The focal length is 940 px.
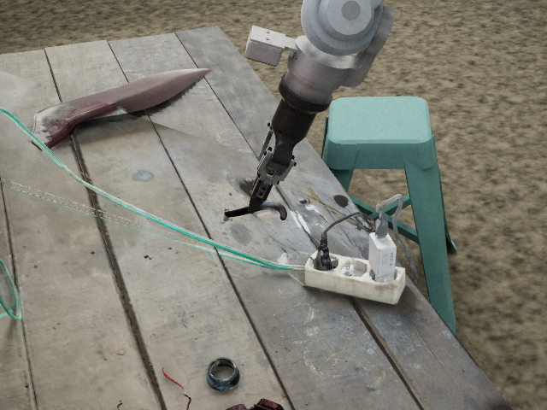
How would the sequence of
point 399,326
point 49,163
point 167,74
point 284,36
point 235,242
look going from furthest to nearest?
point 167,74, point 49,163, point 235,242, point 399,326, point 284,36

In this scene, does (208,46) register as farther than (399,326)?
Yes

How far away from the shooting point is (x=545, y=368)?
2001mm

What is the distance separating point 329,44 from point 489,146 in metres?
1.834

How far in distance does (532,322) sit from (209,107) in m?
0.914

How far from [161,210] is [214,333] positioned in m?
0.317

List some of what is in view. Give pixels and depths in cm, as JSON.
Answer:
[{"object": "maroon pointed slab", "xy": [133, 100], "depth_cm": 174.3}, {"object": "white charger adapter", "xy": [383, 264], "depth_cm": 123.0}, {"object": "turquoise plastic stool", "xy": [362, 145], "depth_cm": 195.2}, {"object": "white power strip", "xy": [344, 267], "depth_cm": 129.2}, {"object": "bent metal rod", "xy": [283, 214], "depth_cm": 125.0}, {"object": "grey charging cable", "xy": [394, 218], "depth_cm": 127.4}]

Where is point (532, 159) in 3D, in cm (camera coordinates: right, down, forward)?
(75.8, -13.4, 274.4)

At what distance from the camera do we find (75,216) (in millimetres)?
1480

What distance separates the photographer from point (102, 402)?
3.696 ft

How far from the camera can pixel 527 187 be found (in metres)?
2.615

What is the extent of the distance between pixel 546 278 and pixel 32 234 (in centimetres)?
132.6

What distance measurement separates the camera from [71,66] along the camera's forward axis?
1.978m

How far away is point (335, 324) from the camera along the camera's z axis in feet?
4.017

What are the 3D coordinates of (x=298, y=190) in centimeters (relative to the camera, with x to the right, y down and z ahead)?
(4.1, -2.4, 150.7)

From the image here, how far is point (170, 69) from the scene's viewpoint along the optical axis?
1.936 m

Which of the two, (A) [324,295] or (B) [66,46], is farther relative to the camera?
(B) [66,46]

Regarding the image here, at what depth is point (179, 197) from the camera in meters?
1.507
